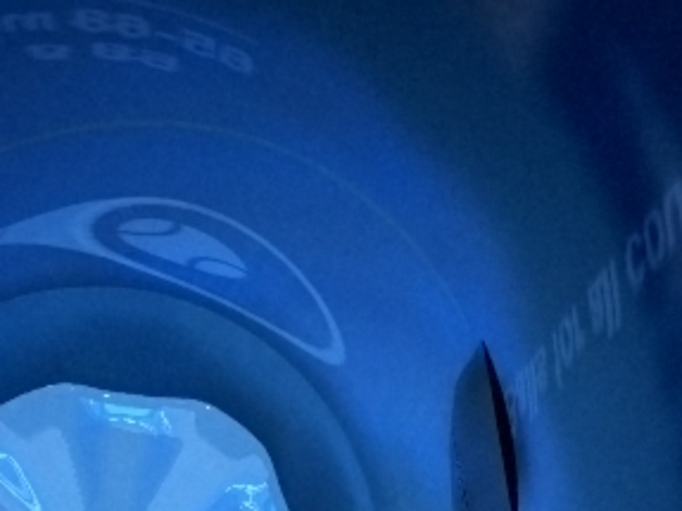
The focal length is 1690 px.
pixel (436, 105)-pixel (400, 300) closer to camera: pixel (436, 105)
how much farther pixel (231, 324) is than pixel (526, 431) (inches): 3.8
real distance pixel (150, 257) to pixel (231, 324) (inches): 0.7
